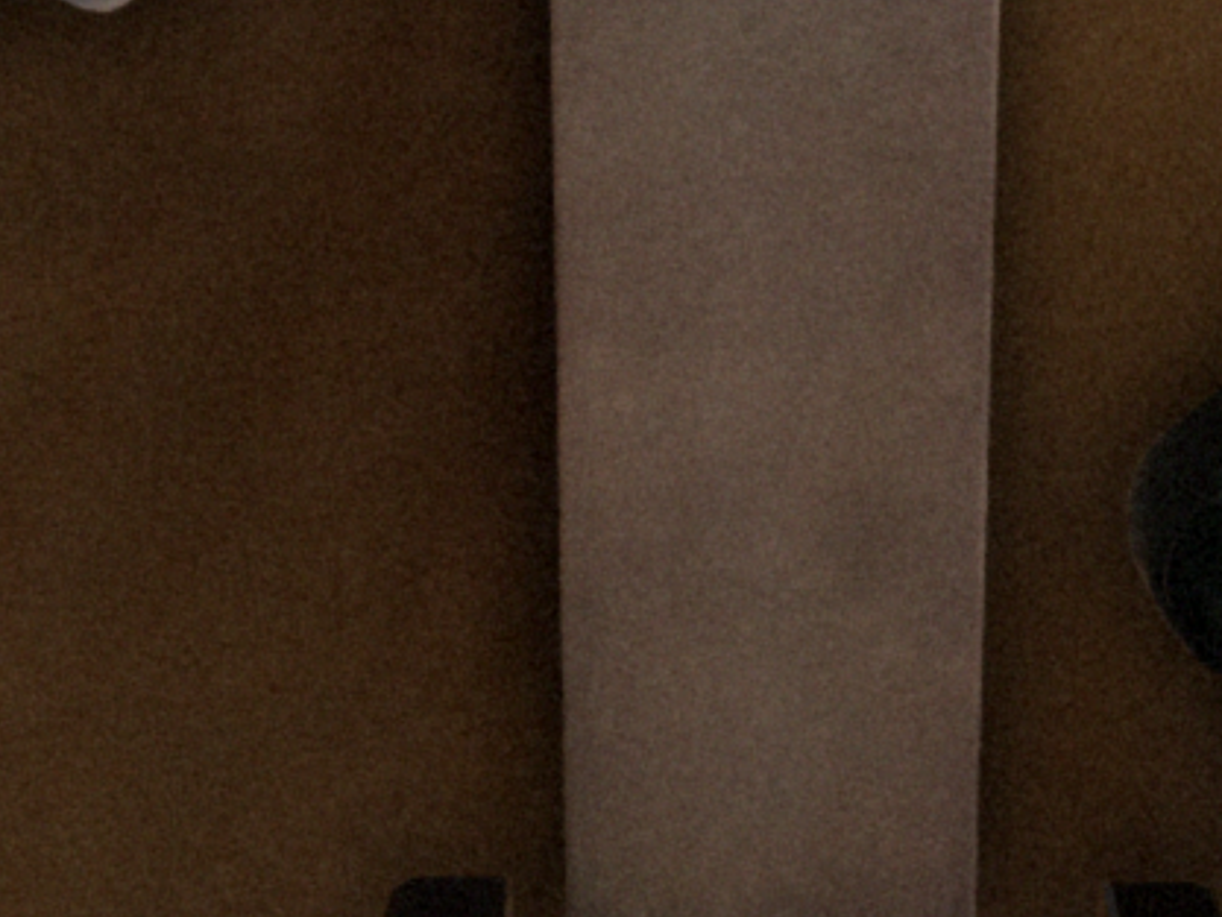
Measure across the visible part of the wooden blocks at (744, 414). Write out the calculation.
Actual size ≈ 2.4 cm
Endpoints: (556, 414), (987, 414)
Size in the image = 987 - 556 = 431 px
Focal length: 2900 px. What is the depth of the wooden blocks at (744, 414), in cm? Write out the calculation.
Depth = focal length × actual size / size in the image = 2900 × 2.4 / 431 = 16.1 cm
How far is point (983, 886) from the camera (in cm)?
18.7
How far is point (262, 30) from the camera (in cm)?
17.2
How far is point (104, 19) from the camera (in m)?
0.17
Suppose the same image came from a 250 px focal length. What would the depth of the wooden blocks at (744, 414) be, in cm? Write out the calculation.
Depth = focal length × actual size / size in the image = 250 × 2.4 / 431 = 1.4 cm
